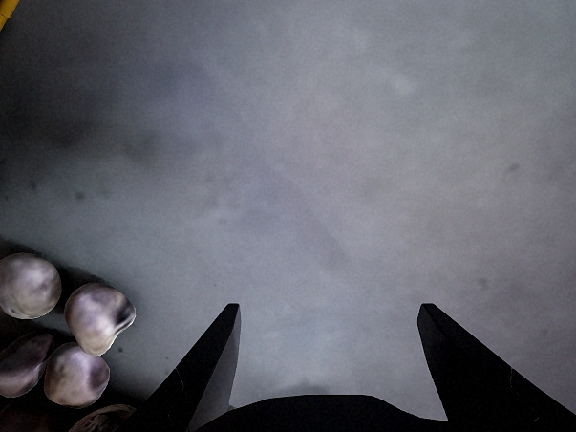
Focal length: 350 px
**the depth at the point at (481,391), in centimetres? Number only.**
9.1

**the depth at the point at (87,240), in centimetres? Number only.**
21.6

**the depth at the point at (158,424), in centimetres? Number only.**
7.8

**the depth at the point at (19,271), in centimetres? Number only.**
20.0

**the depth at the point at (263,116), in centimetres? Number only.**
18.7

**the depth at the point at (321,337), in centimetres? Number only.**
22.6

